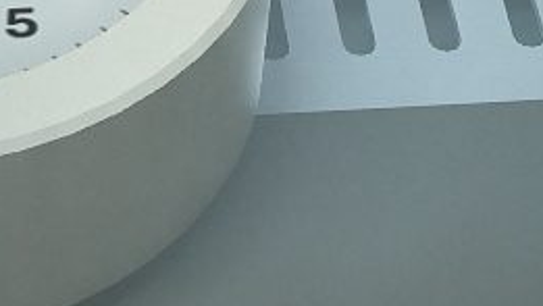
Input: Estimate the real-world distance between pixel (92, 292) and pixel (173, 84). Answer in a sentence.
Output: The distance is about 0.029 m.
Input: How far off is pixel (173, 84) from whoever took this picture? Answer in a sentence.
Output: I'd estimate 0.211 m.
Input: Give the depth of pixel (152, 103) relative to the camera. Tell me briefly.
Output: Roughly 0.210 m.
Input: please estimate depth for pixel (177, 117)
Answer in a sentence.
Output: It's about 0.217 m away.
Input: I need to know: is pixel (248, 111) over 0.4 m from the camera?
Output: no
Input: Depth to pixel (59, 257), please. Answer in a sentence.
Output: I'd say 0.219 m.
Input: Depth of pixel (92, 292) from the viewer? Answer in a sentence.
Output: I'd estimate 0.228 m.
